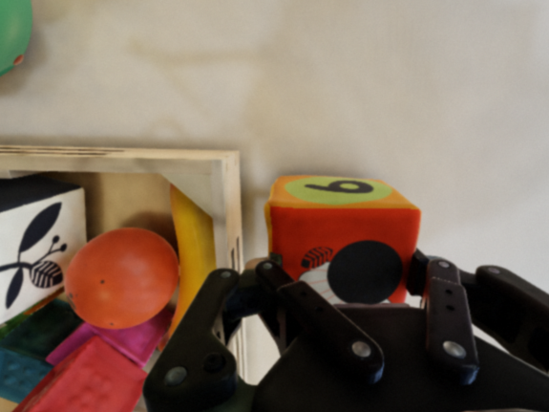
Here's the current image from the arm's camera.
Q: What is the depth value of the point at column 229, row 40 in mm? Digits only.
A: 178
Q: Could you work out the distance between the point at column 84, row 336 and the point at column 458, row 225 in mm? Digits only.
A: 312
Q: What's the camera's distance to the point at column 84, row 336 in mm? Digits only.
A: 191
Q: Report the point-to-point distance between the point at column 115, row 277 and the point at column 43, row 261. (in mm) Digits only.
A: 59
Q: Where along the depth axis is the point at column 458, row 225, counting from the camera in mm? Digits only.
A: 211
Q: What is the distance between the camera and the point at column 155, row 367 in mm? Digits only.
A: 69
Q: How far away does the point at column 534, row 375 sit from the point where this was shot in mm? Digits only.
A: 64
